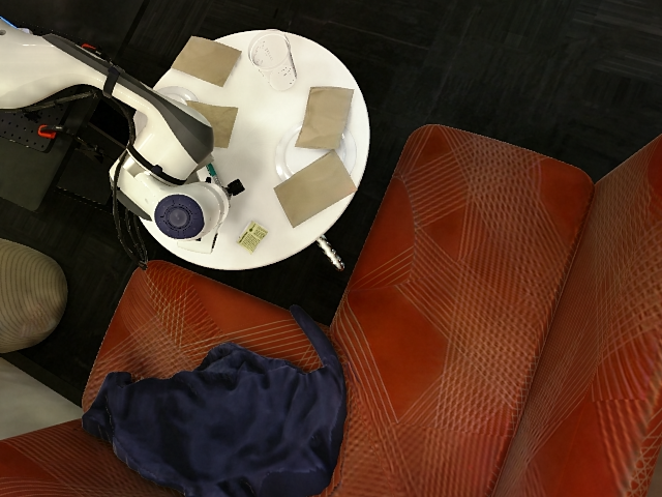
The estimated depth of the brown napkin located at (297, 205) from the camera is 956 millimetres.
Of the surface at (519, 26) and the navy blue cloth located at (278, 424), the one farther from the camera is the surface at (519, 26).
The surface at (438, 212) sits 1178 millimetres from the camera.
